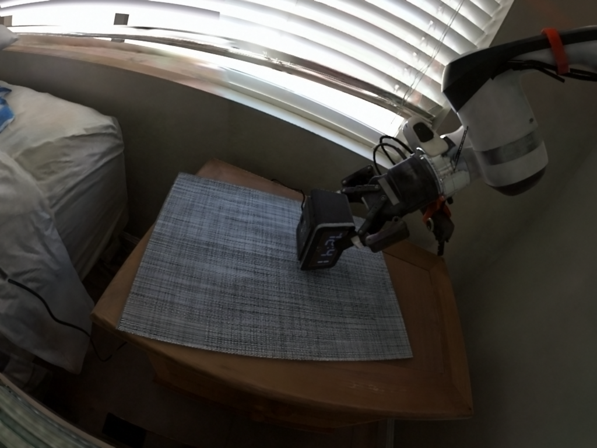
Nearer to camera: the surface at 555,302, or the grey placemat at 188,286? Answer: grey placemat at 188,286
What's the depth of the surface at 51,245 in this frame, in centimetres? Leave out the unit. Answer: 34.4
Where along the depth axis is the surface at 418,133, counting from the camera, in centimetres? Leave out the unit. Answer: 32.4
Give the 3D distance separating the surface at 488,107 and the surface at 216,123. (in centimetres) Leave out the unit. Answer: 57.1
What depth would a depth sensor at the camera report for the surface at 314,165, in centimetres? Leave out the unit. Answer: 63.1
